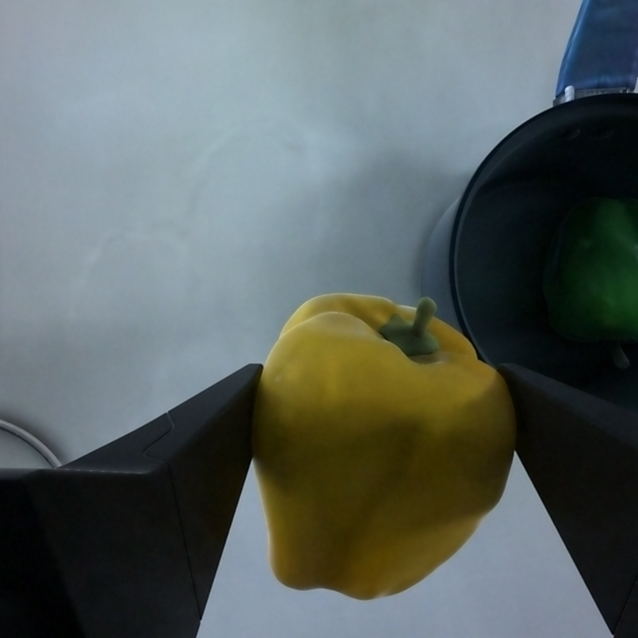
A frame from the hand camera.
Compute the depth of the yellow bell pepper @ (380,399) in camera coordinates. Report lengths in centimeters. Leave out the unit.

8.4

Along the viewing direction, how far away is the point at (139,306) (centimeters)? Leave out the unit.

27.5

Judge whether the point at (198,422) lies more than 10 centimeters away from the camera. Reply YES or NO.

NO

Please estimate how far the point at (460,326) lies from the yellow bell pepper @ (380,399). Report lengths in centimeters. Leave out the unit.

11.9

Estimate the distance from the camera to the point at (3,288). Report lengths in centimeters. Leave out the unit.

27.6

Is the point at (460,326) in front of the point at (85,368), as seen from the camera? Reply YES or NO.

YES

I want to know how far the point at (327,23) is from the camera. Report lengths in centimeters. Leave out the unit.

27.4

